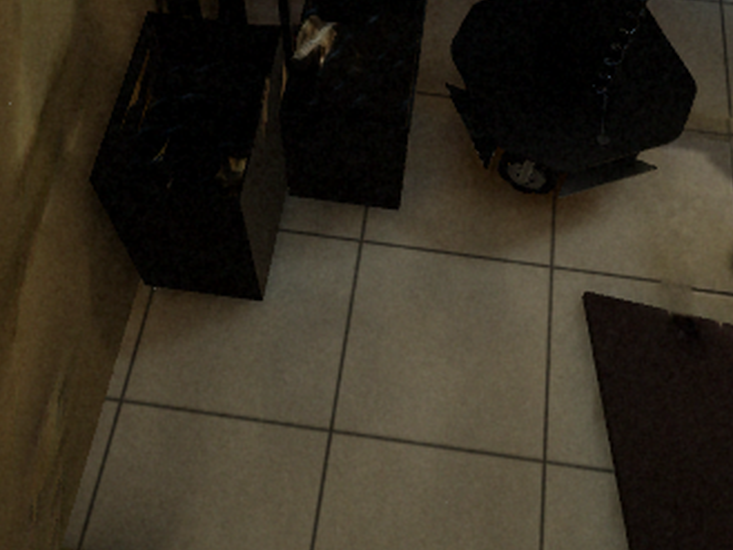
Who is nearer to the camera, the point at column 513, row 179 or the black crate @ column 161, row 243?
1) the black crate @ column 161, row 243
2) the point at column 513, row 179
1)

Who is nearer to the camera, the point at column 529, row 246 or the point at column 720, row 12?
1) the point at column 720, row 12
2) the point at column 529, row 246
2)

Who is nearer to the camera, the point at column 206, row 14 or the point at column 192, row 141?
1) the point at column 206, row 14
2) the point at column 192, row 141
2)

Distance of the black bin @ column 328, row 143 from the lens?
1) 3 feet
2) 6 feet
2)

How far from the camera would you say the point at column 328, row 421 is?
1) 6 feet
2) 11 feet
1)

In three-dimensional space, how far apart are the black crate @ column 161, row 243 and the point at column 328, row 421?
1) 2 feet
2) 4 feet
1)

